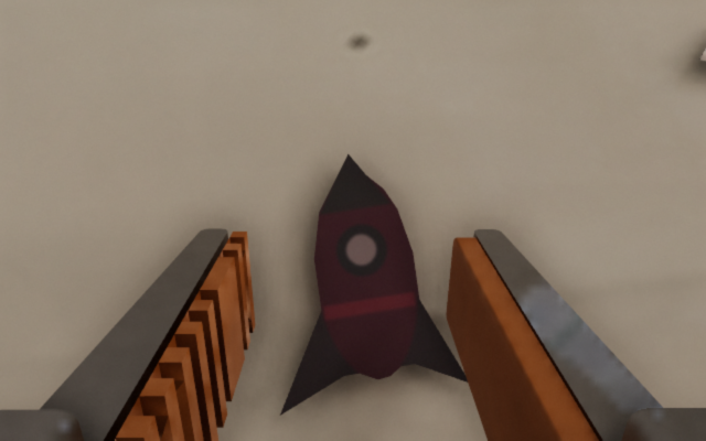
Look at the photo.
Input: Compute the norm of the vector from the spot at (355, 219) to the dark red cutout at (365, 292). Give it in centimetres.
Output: 1.4 centimetres
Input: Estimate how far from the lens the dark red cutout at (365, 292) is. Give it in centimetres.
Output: 8.4 centimetres
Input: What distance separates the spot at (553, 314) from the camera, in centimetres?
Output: 4.8 centimetres
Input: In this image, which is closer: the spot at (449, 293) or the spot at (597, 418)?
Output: the spot at (597, 418)
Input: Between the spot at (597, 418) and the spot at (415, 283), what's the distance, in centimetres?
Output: 5.0 centimetres
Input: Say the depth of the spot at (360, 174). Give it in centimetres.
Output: 9.0 centimetres
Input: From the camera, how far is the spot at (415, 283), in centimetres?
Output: 8.5 centimetres
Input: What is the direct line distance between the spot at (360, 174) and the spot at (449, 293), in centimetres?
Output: 3.1 centimetres
